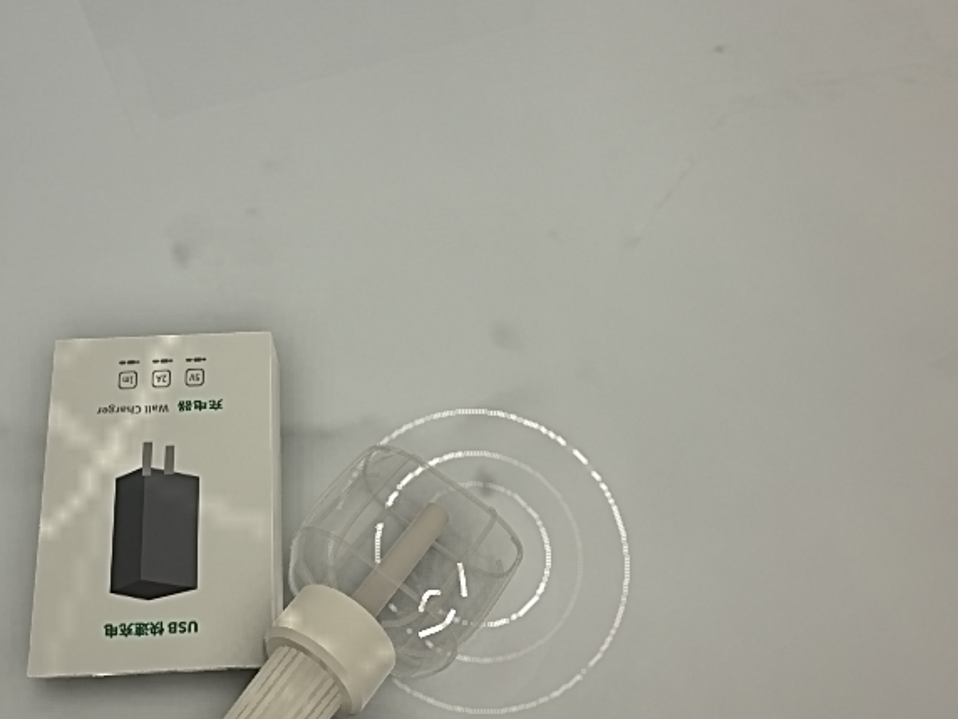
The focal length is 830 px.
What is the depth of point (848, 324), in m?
0.232
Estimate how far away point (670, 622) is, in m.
0.204
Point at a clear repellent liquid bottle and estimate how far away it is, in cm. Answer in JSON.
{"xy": [367, 532], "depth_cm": 17.8}
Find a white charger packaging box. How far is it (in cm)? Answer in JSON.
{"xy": [111, 567], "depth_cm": 18.4}
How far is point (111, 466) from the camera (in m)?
0.192
